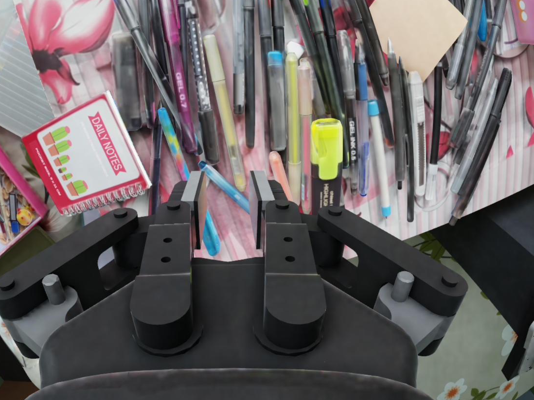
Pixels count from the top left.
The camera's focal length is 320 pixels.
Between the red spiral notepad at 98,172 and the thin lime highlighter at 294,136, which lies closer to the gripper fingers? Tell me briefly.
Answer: The thin lime highlighter is nearer.
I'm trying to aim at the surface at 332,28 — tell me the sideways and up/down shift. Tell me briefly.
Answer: Jog 8.5 centimeters to the right and 9.2 centimeters up.
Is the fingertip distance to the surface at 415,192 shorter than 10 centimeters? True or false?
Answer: false
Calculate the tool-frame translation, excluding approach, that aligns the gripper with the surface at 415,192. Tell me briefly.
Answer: Shift 19.5 centimeters to the right and 5.6 centimeters down.
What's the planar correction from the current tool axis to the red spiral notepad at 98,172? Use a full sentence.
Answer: It's 11.9 centimeters to the left and 3.5 centimeters down in the gripper's frame.
